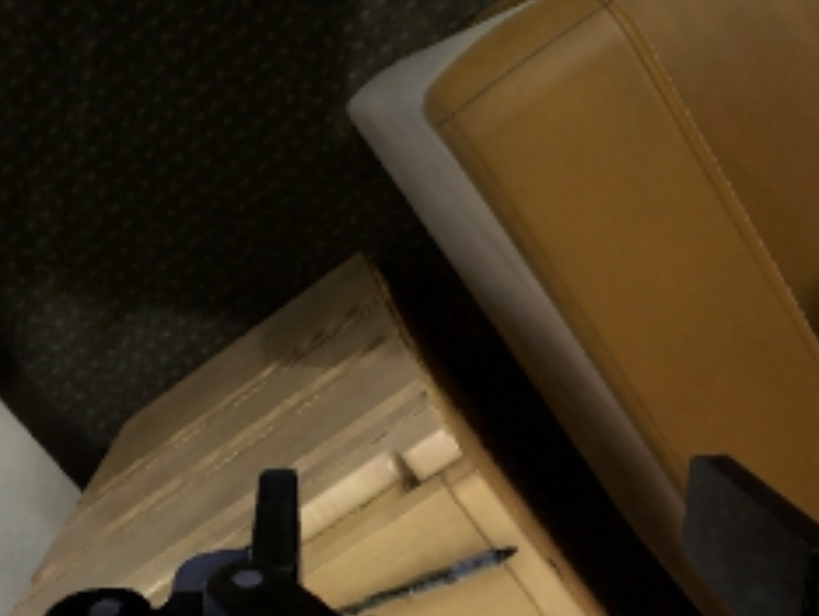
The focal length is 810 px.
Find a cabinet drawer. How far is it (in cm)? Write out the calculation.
Pixel: (208, 453)
Opposite edges: (42, 560), (398, 320)
Apparent span = sqrt((398 - 42)^2 + (560 - 320)^2) = 429 px
Physical span ≈ 38.1 cm
Distance = focal length * physical span / apparent span = 810 * 38.1 / 429 = 71.9 cm
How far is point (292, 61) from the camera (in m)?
1.034
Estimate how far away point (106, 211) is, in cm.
108.6
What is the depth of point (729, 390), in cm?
43.1
